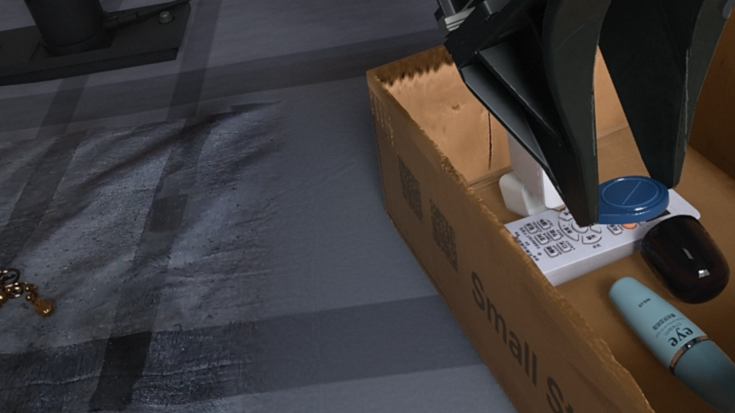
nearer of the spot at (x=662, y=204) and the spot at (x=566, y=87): The spot at (x=566, y=87)
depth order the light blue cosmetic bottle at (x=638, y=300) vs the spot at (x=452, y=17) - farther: The light blue cosmetic bottle at (x=638, y=300)
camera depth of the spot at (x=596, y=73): 52.5 cm
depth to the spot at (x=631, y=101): 30.3 cm
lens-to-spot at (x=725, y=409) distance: 36.6 cm
